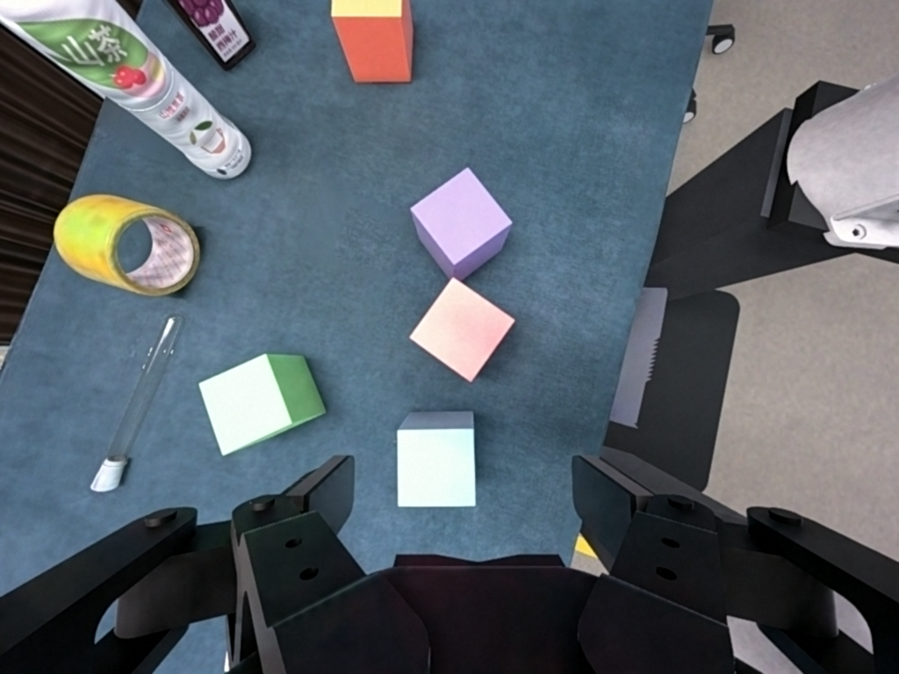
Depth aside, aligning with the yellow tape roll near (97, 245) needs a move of 32.1 cm left and 15.0 cm up.
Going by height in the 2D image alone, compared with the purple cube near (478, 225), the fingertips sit lower.
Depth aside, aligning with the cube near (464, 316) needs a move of 0.9 cm right and 8.8 cm up.
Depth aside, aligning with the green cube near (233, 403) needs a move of 20.4 cm left and 0.8 cm up.
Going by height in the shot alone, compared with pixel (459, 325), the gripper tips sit lower.
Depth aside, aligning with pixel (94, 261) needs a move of 33.0 cm left and 13.8 cm up.
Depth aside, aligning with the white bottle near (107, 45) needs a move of 25.4 cm left and 27.6 cm up.
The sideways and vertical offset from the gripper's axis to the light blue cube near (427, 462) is 2.5 cm left and 4.4 cm down.
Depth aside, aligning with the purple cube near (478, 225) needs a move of 2.2 cm right and 17.4 cm up.
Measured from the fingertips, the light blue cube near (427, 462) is 15.3 cm away.
